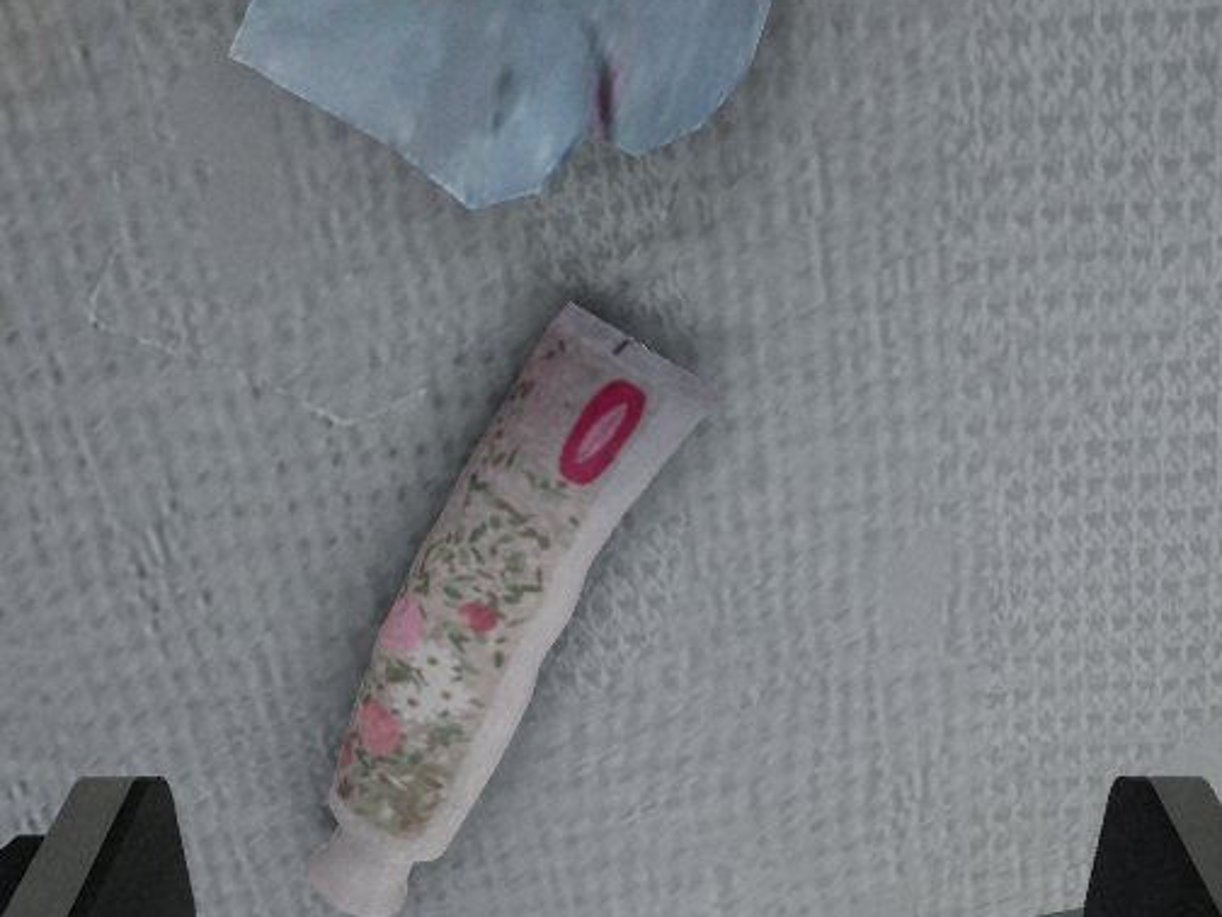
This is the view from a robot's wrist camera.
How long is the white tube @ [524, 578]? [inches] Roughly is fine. It's about 6 in long.
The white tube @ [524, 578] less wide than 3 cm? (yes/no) No.
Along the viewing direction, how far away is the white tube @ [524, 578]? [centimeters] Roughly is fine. The depth is 38 cm.
